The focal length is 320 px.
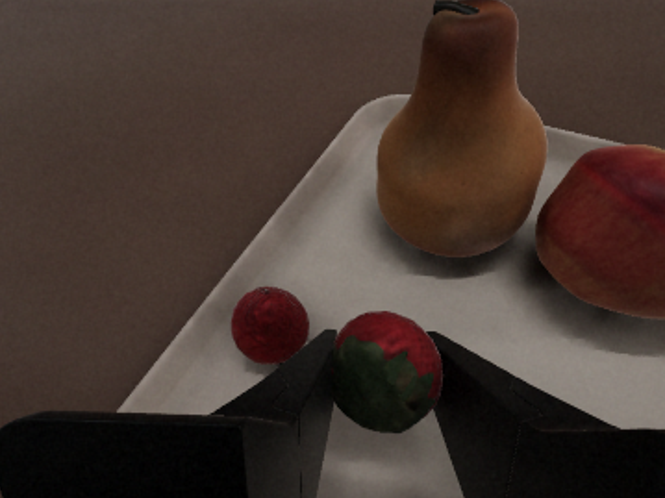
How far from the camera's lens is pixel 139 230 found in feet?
0.638

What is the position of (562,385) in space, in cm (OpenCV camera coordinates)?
(9.2, 5.5, 12.4)

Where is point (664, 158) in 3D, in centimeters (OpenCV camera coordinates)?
(10.7, -2.9, 10.3)

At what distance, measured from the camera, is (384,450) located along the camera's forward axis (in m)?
0.117

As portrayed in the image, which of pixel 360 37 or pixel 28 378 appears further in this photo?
pixel 360 37

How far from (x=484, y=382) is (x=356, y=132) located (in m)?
0.175

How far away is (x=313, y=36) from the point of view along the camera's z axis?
1.024 ft

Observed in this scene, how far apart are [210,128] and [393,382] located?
23.4 centimetres

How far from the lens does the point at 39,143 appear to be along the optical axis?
252mm

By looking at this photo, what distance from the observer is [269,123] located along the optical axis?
0.243 metres

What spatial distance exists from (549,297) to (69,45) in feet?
1.560

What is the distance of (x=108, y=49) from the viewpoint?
1.084ft

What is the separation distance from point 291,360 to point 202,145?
0.668 feet

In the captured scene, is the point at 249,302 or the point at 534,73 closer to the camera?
the point at 249,302

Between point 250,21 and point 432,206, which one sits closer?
point 432,206

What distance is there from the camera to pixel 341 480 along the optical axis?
11.3 centimetres

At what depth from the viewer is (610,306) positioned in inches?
4.70
